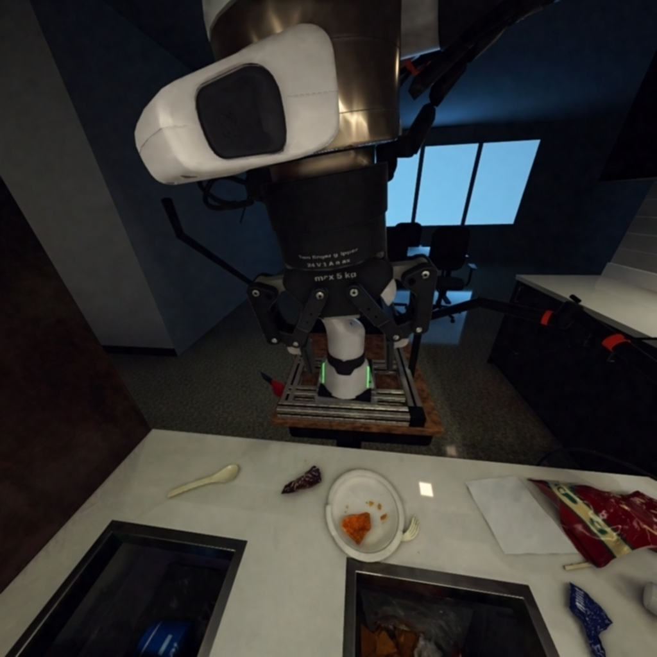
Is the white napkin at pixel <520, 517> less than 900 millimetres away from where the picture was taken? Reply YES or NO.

YES.

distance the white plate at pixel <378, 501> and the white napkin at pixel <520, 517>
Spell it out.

Two hundred sixty-nine millimetres.

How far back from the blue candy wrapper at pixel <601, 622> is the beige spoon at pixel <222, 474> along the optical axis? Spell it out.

Two hundred three millimetres.

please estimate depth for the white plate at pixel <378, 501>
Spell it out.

Four hundred seventy-one millimetres.

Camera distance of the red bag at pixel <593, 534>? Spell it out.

Three hundred ninety-nine millimetres.

